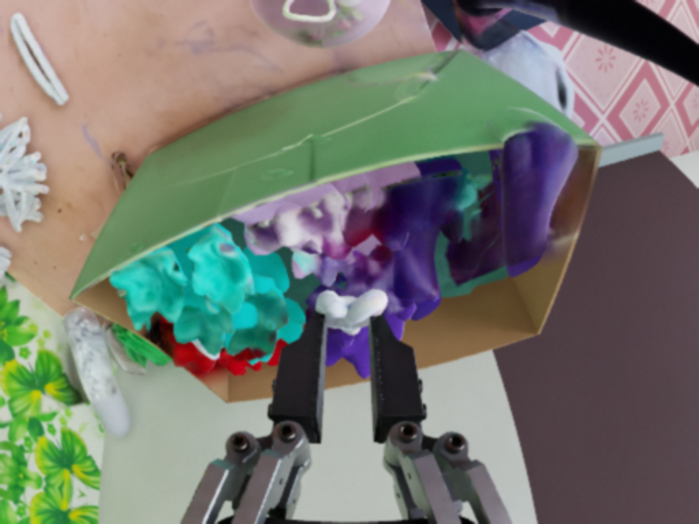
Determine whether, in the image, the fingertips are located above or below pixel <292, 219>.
In the image, the fingertips are below pixel <292, 219>.

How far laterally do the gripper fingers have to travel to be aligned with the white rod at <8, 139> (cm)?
29.0 cm to the left to line up with the white rod at <8, 139>.

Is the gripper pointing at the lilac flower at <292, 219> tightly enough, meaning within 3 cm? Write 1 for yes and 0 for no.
0

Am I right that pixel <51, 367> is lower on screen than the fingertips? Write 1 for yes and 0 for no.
1.

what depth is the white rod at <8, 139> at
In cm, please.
That's 15.2 cm.

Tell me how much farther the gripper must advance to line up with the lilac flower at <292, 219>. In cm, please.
Something like 1.3 cm.

